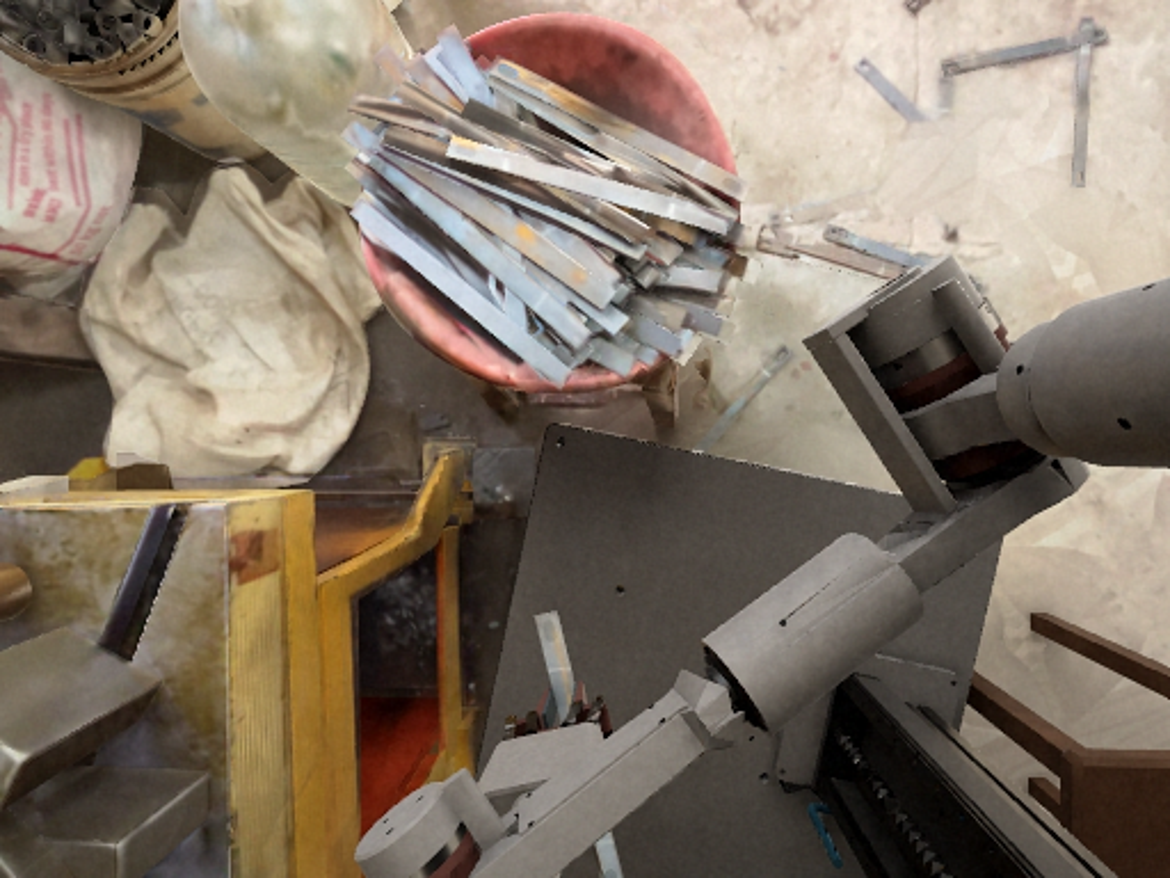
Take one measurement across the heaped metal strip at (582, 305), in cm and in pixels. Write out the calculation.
True size ≈ 11.1 cm
Endpoints: (525, 273), (625, 330)
Size in the image = sqrt((625 - 525)^2 + (330 - 273)^2) = 115 px
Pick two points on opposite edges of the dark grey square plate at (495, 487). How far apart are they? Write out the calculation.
True size ≈ 11.4 cm
Endpoints: (495, 448), (495, 519)
Size in the image = 519 - 448 = 71 px
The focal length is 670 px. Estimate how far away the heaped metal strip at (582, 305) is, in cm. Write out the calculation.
Distance from the camera = focal length * true size / size in the image = 670 * 11.1 / 115 = 64.7 cm
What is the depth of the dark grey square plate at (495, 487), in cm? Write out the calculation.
Distance from the camera = focal length * true size / size in the image = 670 * 11.4 / 71 = 107.6 cm
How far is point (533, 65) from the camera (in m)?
0.687
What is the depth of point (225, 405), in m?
1.196
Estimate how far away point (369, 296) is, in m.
1.212
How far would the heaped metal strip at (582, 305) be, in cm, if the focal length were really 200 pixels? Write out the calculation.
Distance from the camera = focal length * true size / size in the image = 200 * 11.1 / 115 = 19.3 cm
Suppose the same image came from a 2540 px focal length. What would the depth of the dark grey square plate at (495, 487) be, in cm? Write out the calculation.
Distance from the camera = focal length * true size / size in the image = 2540 * 11.4 / 71 = 407.8 cm
